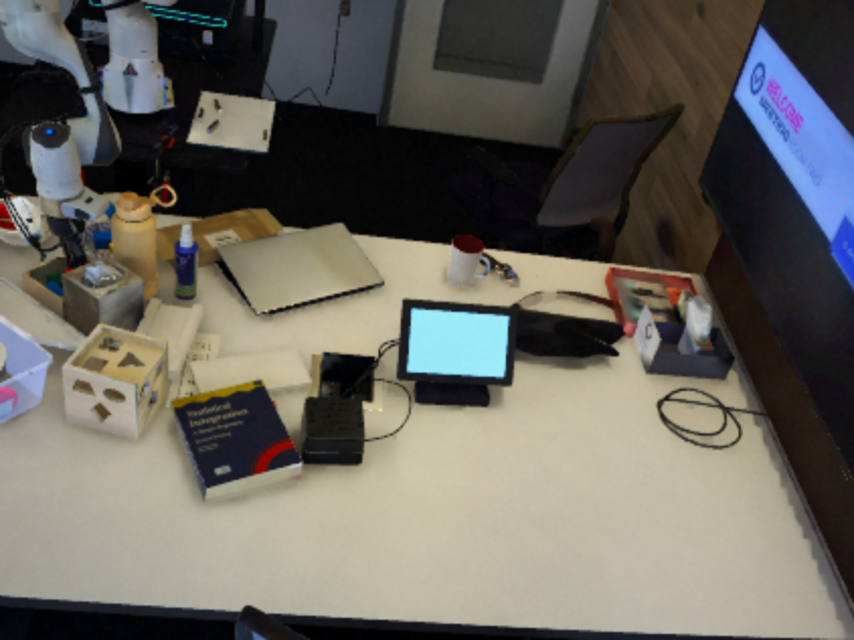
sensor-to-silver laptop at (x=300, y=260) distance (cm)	227
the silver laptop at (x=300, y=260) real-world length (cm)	34
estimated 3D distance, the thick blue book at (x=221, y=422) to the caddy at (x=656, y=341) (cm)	102
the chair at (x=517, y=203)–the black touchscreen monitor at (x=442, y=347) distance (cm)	144
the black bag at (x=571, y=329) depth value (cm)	229
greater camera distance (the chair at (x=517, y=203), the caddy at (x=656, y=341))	chair
